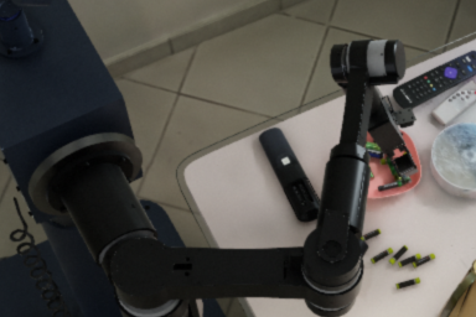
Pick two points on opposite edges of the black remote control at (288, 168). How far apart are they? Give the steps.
Physical size ≈ 19.7 cm
Edges: (268, 128), (314, 220)
Size in the image = √((314 − 268)² + (220 − 128)²) = 103 px
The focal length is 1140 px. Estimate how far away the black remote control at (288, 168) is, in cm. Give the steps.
Distance = focal length × physical size / size in the image = 1140 × 19.7 / 103 = 218.0 cm
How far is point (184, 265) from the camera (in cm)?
148.8
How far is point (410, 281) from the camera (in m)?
2.002
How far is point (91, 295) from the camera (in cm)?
224.6
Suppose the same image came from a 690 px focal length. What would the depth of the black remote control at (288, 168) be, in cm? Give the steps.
Distance = focal length × physical size / size in the image = 690 × 19.7 / 103 = 132.0 cm
